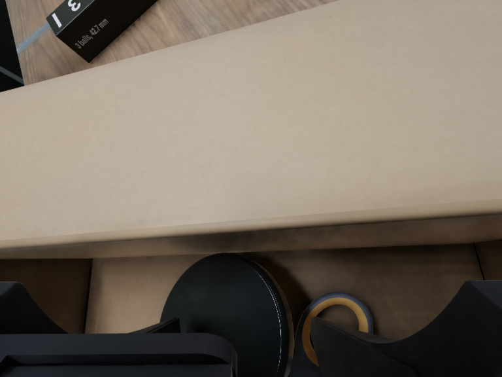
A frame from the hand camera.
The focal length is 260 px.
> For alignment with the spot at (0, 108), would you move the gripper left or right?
left
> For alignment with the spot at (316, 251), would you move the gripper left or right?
right
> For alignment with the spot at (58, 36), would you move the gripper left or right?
left
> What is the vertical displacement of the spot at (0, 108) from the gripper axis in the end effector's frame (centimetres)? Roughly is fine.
11 centimetres up
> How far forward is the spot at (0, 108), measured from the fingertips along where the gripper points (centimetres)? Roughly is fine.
6 centimetres
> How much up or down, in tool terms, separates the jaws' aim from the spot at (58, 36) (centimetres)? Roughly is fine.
17 centimetres up
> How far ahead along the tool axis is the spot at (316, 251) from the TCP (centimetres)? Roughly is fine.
5 centimetres
